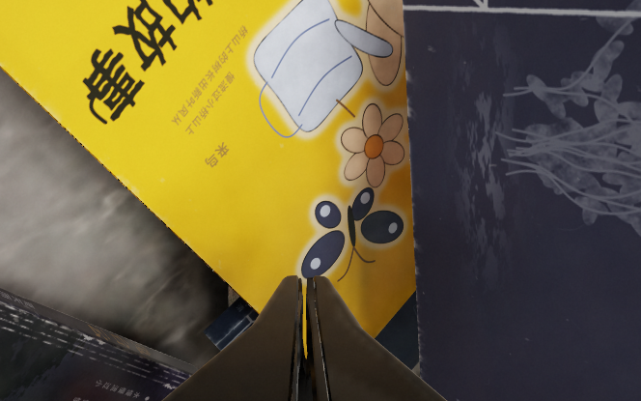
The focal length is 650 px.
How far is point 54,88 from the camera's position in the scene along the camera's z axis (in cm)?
15.5

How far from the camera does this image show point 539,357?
0.514ft

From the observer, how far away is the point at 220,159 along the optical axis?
18.7cm

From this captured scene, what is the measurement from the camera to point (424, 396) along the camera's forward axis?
0.262ft

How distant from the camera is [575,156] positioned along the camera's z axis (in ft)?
0.429

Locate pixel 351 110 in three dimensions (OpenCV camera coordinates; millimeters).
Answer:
(10, -29, 210)

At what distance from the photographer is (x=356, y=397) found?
0.080m

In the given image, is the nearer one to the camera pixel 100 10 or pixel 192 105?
pixel 100 10

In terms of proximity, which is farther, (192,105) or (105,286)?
(105,286)

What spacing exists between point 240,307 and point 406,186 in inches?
2.90

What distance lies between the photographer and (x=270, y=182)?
0.200 meters

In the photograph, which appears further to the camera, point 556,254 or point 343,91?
point 343,91

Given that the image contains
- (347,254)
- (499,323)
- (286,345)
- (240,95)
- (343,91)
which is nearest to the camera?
(286,345)

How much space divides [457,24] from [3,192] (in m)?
0.134

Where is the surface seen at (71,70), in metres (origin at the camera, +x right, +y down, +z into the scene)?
(-0.060, -0.031, 0.156)

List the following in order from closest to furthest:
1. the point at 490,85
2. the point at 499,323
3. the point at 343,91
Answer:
the point at 490,85 → the point at 499,323 → the point at 343,91

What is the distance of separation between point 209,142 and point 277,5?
0.043m

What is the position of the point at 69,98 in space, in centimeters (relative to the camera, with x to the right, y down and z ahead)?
(-6.1, -2.5, 15.8)

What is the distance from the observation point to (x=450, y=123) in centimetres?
14.8

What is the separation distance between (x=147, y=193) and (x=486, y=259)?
0.298 ft

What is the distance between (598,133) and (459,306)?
60 mm

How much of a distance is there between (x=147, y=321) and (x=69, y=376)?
36 millimetres

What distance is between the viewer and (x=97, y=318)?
224 millimetres
